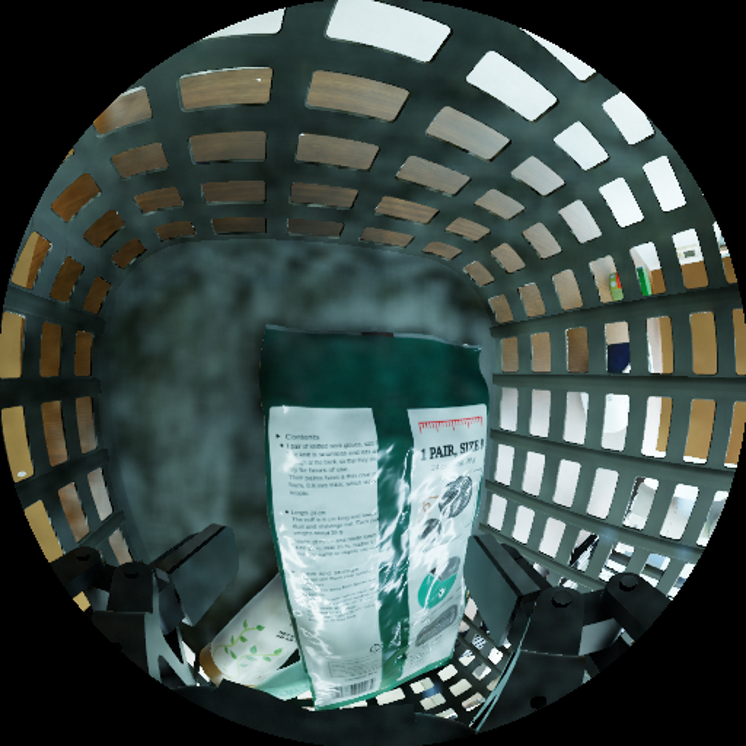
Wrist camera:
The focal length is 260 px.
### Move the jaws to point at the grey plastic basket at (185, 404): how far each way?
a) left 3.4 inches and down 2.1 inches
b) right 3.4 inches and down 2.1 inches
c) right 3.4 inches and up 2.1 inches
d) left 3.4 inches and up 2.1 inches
d

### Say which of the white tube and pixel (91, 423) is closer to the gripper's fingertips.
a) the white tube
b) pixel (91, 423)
a

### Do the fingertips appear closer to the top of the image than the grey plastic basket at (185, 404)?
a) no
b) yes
a

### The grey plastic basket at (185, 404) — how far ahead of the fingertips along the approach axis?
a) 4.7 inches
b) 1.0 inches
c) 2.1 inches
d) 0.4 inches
b

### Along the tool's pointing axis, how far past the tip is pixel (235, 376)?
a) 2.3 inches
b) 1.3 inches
b

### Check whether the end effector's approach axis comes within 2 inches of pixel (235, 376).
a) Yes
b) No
b

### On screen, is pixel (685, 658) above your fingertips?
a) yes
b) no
b

